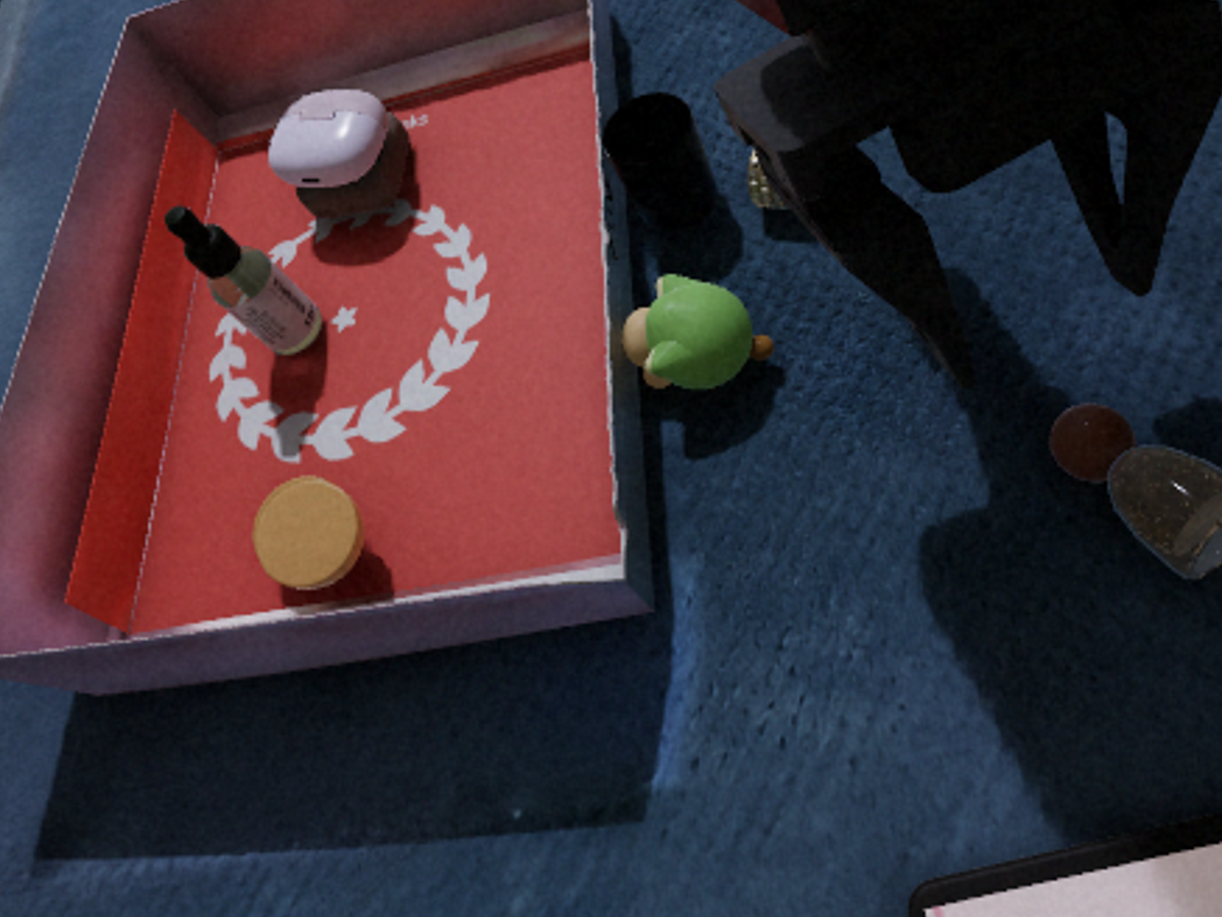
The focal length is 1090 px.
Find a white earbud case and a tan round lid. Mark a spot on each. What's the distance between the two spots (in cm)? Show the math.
White earbud case: pixel (328, 132), depth ~ 47.0 cm
Tan round lid: pixel (292, 526), depth ~ 38.8 cm
Difference across the image ~ 15.8 cm
Depth difference = 47.0 - 38.8 = 8.2 cm
Total distance = sqrt(difference across the image**2 + depth difference**2) = sqrt(15.8**2 + 8.2**2) = 17.8 cm
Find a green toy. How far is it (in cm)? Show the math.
Location: (711, 350)
Edges: (643, 373), (737, 299)
Size in the image = sqrt((737 - 643)**2 + (373 - 299)**2) = 120 px
Physical size ~ 4.2 cm
Depth = focal length * physical size / size in the image = 1090 * 4.2 / 120 = 38.1 cm
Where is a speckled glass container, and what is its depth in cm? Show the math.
Location: (1209, 518)
Edges: (1146, 545), (1208, 461)
Size in the image = sqrt((1208 - 1146)**2 + (545 - 461)**2) = 104 px
Physical size ~ 2.9 cm
Depth = focal length * physical size / size in the image = 1090 * 2.9 / 104 = 30.4 cm
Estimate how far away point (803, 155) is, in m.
0.235
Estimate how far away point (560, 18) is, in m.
0.527
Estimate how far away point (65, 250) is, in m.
0.462
